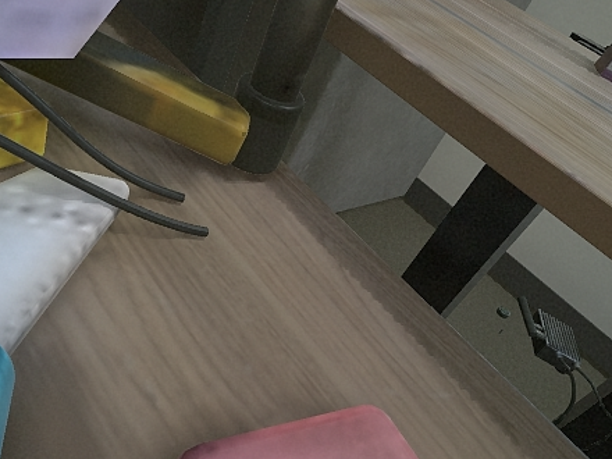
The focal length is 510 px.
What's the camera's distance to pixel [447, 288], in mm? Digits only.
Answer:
1274
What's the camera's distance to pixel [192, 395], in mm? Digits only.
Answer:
224
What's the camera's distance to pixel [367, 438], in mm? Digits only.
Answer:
214
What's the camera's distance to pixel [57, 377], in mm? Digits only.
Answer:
205
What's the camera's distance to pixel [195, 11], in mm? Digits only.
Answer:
906
